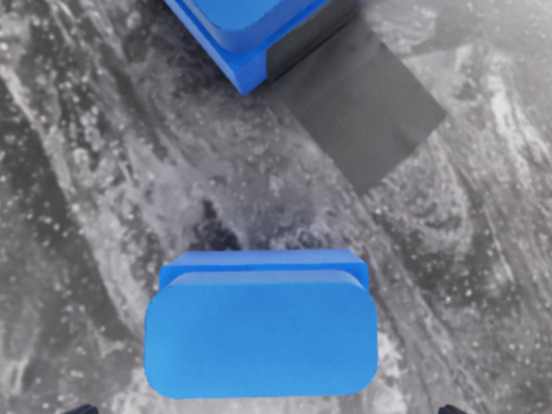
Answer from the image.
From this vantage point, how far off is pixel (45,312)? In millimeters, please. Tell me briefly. Close to 188 millimetres.
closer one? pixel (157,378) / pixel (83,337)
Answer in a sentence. Pixel (157,378) sits closer.
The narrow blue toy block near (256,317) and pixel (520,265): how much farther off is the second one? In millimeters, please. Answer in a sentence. That's about 57 millimetres.
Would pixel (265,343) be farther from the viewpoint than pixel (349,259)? nope
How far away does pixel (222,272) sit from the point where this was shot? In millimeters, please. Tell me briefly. Close to 147 millimetres.
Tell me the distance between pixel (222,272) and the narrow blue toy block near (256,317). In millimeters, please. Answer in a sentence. It comes to 23 millimetres.
